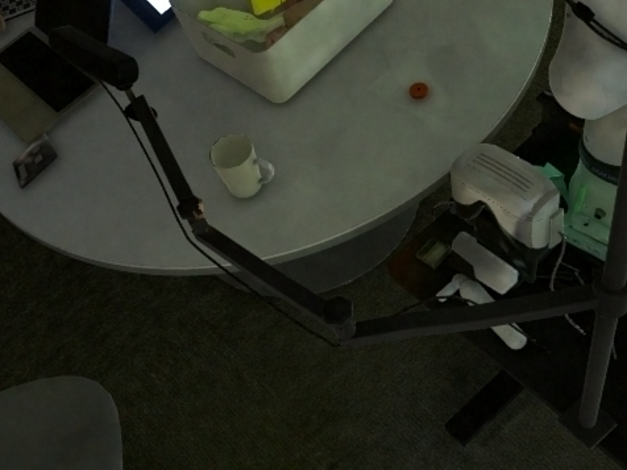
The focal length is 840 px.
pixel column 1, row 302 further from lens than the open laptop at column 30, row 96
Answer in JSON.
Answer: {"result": true}
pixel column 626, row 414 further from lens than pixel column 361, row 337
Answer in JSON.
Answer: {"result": true}
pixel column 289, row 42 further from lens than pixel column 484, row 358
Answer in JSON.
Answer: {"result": false}
